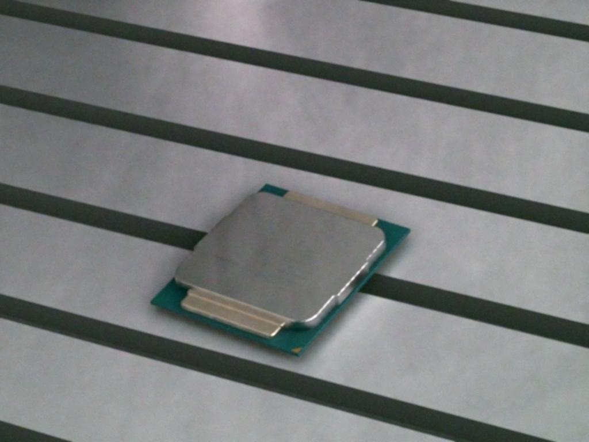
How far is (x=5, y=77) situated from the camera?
2.125 feet

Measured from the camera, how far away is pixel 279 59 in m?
0.64

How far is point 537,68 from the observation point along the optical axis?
62.0 centimetres

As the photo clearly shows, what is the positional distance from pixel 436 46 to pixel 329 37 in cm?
3.3

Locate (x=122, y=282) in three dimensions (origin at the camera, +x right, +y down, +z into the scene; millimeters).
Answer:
(-45, 16, 567)

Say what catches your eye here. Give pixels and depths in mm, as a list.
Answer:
- cpu [306, 273]: 552 mm

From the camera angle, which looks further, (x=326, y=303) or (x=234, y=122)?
(x=234, y=122)

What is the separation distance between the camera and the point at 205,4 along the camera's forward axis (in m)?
0.67

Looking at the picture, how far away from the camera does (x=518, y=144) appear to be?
59.4 cm

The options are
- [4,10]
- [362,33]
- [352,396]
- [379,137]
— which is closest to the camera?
[352,396]

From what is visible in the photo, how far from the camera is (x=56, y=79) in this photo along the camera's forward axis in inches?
25.35

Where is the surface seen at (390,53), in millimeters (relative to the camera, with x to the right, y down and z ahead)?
(28, -48, 634)

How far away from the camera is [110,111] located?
24.81 inches

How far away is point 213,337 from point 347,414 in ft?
0.15

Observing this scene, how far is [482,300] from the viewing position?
21.52 inches

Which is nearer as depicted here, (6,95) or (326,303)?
(326,303)

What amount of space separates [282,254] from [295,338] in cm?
2.9

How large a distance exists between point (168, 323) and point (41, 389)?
37mm
